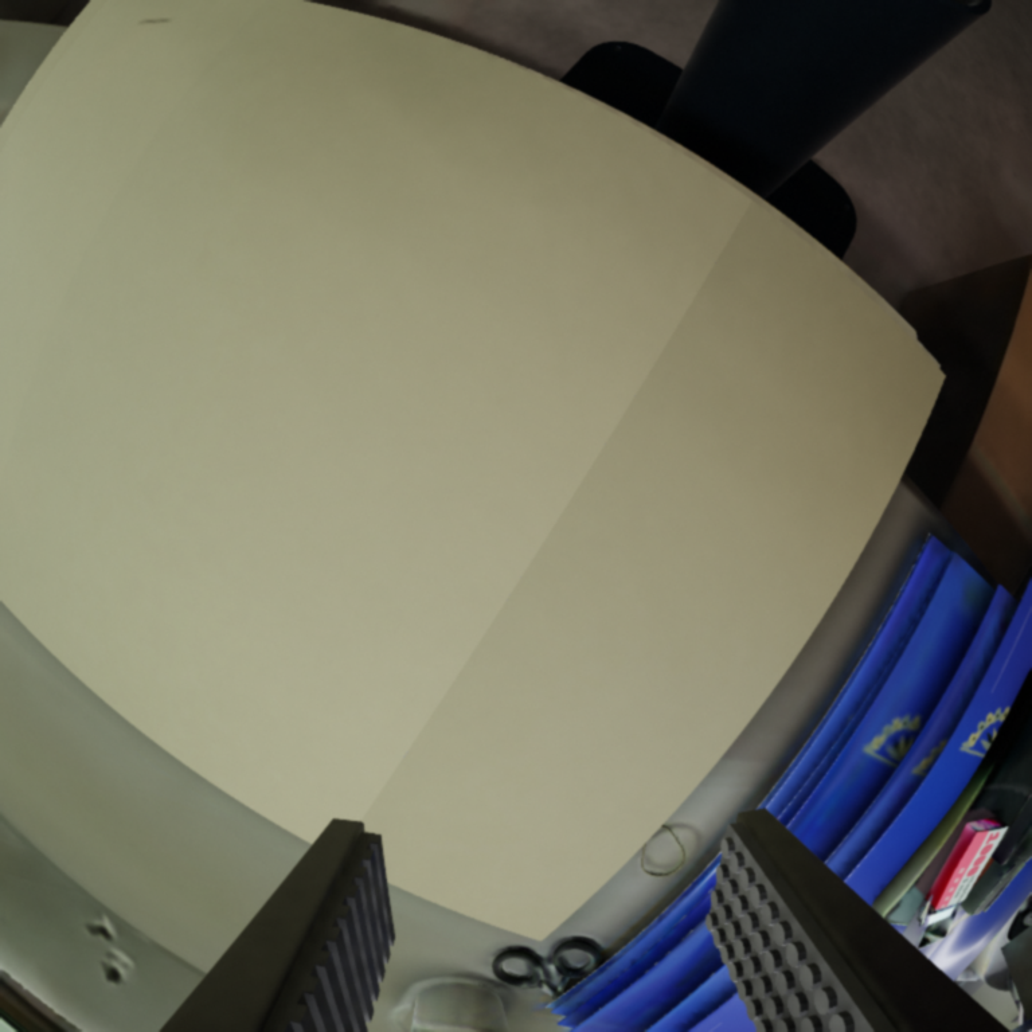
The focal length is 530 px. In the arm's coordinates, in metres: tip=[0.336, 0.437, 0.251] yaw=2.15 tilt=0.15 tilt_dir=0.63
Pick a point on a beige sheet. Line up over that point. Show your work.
Beige sheet: pixel (733, 182)
Going straight down, the gripper lands at: (526, 594)
Gap right in the image ≈ 0.094 m
Gap up in the image ≈ 0.187 m
Image right, in the arm's axes = (cos(yaw), sin(yaw)) = (cos(2.15), sin(2.15)) = (-0.547, 0.837)
Image up, in the arm's axes = (-sin(yaw), cos(yaw)) = (-0.837, -0.547)
Move = gap right * image right + gap up * image up = 0.094 * (-0.547, 0.837) + 0.187 * (-0.837, -0.547) = (-0.208, -0.024) m
New position = tip + move = (0.336, 0.437) + (-0.208, -0.024) = (0.128, 0.413) m
Distance to move = sqrt((-0.208)^2 + (-0.024)^2) = 0.209 m
Lined up already (within 0.02 m)? 0.209 >= 0.02, so no
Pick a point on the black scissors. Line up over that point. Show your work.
Black scissors: pixel (563, 970)
Going straight down, the gripper lands at: (526, 594)
Gap right in the image ≈ 0.029 m
Gap up in the image ≈ -0.276 m
Image right, in the arm's axes = (cos(yaw), sin(yaw)) = (cos(2.15), sin(2.15)) = (-0.547, 0.837)
Image up, in the arm's axes = (-sin(yaw), cos(yaw)) = (-0.837, -0.547)
Move = gap right * image right + gap up * image up = 0.029 * (-0.547, 0.837) + (-0.276) * (-0.837, -0.547) = (0.215, 0.175) m
New position = tip + move = (0.336, 0.437) + (0.215, 0.175) = (0.551, 0.612) m
Distance to move = sqrt(0.215^2 + 0.175^2) = 0.277 m
Lined up already (within 0.02 m)? 0.277 >= 0.02, so no
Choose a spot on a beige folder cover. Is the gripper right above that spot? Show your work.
Beige folder cover: pixel (386, 509)
Going straight down, the gripper lands at: (526, 594)
Gap right in the image ≈ -0.059 m
Gap up in the image ≈ 0.036 m
Image right, in the arm's axes = (cos(yaw), sin(yaw)) = (cos(2.15), sin(2.15)) = (-0.547, 0.837)
Image up, in the arm's axes = (-sin(yaw), cos(yaw)) = (-0.837, -0.547)
Move = gap right * image right + gap up * image up = -0.059 * (-0.547, 0.837) + 0.036 * (-0.837, -0.547) = (0.002, -0.069) m
New position = tip + move = (0.336, 0.437) + (0.002, -0.069) = (0.338, 0.368) m
Distance to move = sqrt(0.002^2 + (-0.069)^2) = 0.069 m
Lined up (within 0.02 m)? 0.069 >= 0.02, so no
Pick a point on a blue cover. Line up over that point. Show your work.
Blue cover: pixel (878, 867)
Going straight down, the gripper lands at: (526, 594)
Gap right in the image ≈ 0.185 m
Gap up in the image ≈ -0.143 m
Image right, in the arm's axes = (cos(yaw), sin(yaw)) = (cos(2.15), sin(2.15)) = (-0.547, 0.837)
Image up, in the arm's axes = (-sin(yaw), cos(yaw)) = (-0.837, -0.547)
Move = gap right * image right + gap up * image up = 0.185 * (-0.547, 0.837) + (-0.143) * (-0.837, -0.547) = (0.018, 0.233) m
New position = tip + move = (0.336, 0.437) + (0.018, 0.233) = (0.354, 0.670) m
Distance to move = sqrt(0.018^2 + 0.233^2) = 0.234 m
Lined up already (within 0.02 m)? 0.234 >= 0.02, so no
